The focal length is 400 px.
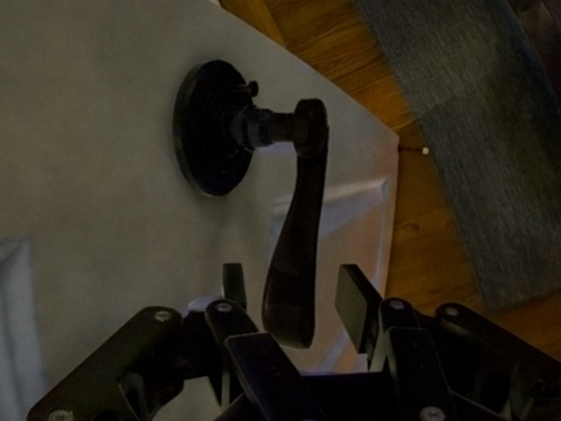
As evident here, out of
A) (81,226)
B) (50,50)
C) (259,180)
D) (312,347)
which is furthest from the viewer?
(312,347)

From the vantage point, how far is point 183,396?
0.18 m

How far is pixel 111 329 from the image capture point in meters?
0.13

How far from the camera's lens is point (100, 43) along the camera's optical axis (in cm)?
11.4

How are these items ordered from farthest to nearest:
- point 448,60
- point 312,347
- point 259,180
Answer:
1. point 448,60
2. point 312,347
3. point 259,180

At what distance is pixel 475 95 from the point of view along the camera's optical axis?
916mm

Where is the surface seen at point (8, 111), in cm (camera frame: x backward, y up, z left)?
(-8.7, 2.7, 7.3)

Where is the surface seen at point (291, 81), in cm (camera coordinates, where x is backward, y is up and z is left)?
(-27.0, 9.1, -0.9)

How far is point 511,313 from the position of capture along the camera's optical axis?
0.93m

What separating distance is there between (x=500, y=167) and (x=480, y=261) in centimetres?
24.7

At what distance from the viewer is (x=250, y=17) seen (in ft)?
3.73

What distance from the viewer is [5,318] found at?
9.6 cm

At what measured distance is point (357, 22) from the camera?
1.02m

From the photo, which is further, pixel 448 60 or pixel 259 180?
pixel 448 60

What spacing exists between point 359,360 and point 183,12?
81.2 cm

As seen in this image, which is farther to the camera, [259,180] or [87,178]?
[259,180]

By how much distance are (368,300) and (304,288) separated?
0.03 metres

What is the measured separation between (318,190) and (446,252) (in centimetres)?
94.1

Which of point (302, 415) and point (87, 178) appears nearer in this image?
point (302, 415)

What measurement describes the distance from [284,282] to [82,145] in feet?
0.31

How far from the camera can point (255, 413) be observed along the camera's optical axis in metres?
0.08

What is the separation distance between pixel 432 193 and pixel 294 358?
2.542 ft

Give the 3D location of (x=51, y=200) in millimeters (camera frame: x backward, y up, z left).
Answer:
(-105, 3, 68)
